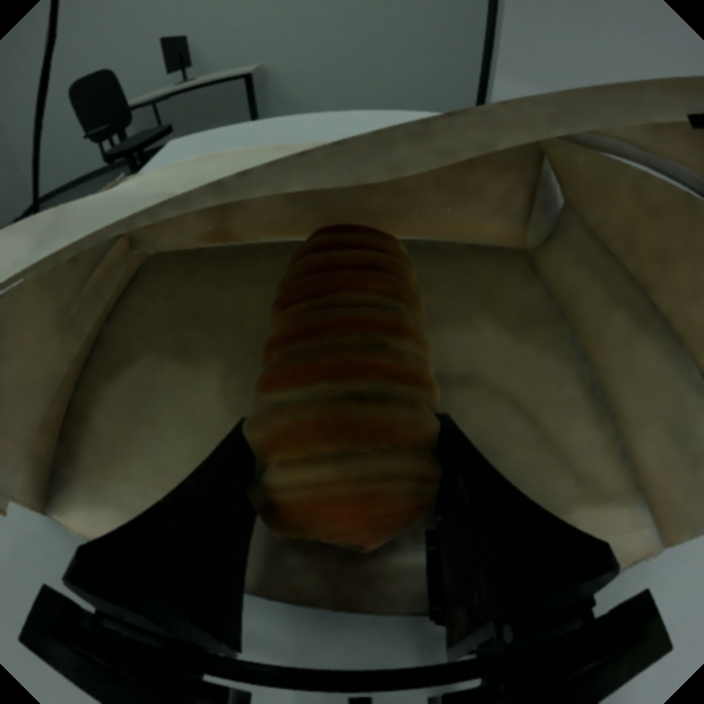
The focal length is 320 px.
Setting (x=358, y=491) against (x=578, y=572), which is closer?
(x=578, y=572)

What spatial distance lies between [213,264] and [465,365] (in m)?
0.180

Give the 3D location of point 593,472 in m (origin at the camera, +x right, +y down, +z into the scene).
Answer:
(0.102, 0.051, 0.104)

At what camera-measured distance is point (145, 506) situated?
10.5 cm

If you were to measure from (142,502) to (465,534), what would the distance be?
12.4 centimetres

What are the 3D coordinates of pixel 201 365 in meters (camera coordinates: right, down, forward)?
(-0.075, 0.007, 0.150)

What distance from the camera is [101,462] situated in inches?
4.60

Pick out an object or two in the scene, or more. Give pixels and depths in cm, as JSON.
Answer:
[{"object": "long bread", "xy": [343, 288], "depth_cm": 11.3}]

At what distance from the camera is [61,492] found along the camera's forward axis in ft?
0.361

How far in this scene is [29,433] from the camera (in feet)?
0.294

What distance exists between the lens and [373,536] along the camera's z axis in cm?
7.5

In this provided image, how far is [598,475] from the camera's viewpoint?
0.335 feet

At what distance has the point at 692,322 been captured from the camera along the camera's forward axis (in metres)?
0.068

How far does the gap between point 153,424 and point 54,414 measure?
72 mm

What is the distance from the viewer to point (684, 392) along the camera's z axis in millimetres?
72

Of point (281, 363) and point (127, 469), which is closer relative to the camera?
point (281, 363)

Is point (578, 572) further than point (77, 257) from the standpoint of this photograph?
No

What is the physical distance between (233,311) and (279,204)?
6.9 centimetres
